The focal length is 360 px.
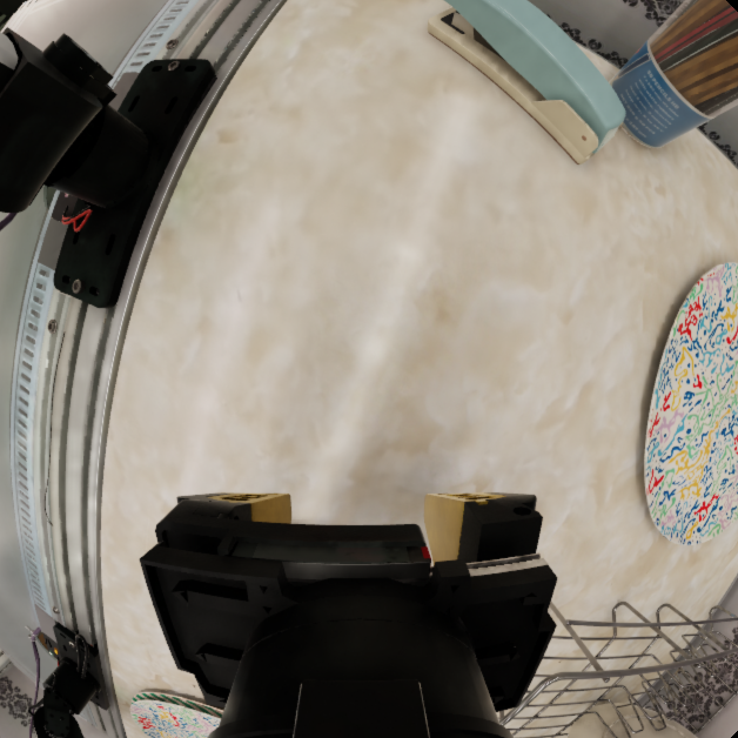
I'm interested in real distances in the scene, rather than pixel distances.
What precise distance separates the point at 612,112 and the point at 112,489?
1.436ft

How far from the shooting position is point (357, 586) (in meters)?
0.067

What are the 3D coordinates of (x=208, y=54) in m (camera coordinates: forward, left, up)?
(0.186, 0.123, 0.247)

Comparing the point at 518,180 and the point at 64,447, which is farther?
the point at 64,447

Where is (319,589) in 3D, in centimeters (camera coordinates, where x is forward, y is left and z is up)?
(6.7, 1.0, -4.7)

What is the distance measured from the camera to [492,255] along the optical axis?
201mm

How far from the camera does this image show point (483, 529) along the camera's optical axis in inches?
3.61

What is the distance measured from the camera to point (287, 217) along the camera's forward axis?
20.1cm

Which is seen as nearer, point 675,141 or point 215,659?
point 215,659

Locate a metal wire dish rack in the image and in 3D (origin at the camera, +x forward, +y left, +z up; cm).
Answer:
(595, 663), at (12.7, -13.0, -16.6)

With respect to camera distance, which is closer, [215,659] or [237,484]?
[215,659]

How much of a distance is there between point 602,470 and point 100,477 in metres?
0.385

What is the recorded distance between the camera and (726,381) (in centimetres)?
20.0

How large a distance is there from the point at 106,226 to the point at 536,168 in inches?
11.64

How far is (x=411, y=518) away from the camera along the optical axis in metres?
0.219

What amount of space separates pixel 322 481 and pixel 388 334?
0.326 ft

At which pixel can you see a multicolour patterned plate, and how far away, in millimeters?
(708, 357), 199 millimeters

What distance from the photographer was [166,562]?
6.3cm

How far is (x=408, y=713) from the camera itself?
0.095 ft
